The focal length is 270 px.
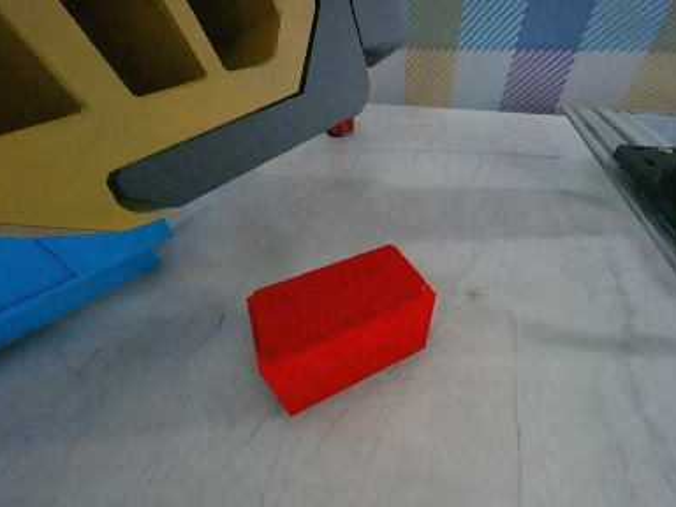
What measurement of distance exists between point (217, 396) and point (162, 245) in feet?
0.422

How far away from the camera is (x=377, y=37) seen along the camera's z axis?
0.044 metres

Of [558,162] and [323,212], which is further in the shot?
[558,162]

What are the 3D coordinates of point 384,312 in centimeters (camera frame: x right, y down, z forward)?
(1.8, 2.1, 9.2)

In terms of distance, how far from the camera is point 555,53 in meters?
0.357

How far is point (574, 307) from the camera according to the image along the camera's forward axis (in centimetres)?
12.2

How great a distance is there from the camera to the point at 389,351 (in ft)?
0.353

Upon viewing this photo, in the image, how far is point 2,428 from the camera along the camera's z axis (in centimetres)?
12.6

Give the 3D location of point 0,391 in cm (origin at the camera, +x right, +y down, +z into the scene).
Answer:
(-13.9, 5.9, 13.8)

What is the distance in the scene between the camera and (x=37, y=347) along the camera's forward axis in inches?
6.06

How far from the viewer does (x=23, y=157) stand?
1.06 inches

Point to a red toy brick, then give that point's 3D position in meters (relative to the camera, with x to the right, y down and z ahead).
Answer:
(314, 310), at (-0.006, 0.019, 0.091)

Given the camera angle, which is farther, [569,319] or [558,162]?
[558,162]

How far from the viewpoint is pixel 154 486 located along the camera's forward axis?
0.101 metres

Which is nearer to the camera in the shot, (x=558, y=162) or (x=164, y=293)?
(x=164, y=293)

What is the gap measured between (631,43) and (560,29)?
9.7 cm

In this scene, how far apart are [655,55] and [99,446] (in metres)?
0.671

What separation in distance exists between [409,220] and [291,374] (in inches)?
5.60
